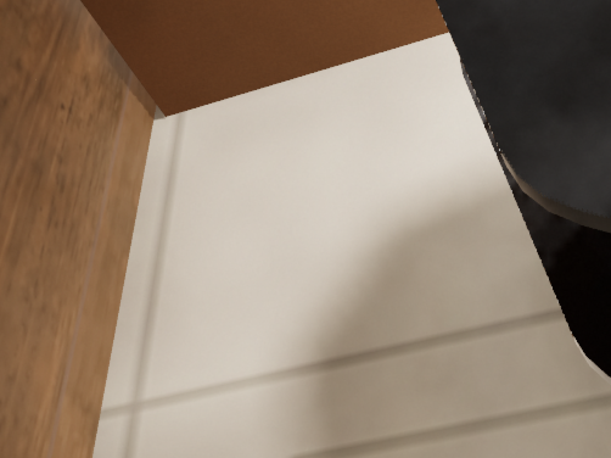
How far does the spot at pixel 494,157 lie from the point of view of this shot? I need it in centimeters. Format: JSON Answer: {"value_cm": 91.6}
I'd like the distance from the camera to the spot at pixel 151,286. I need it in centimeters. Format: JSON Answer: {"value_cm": 99.7}
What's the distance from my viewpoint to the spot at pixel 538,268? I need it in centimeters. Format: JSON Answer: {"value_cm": 82.1}
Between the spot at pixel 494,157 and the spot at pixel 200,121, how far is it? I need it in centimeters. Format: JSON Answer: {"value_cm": 37.6}
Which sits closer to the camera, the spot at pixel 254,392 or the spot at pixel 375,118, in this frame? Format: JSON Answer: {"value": "spot at pixel 254,392"}
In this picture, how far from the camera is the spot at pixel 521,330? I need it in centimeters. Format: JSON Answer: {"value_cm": 79.2}
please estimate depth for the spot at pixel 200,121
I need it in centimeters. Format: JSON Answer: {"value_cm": 113.2}
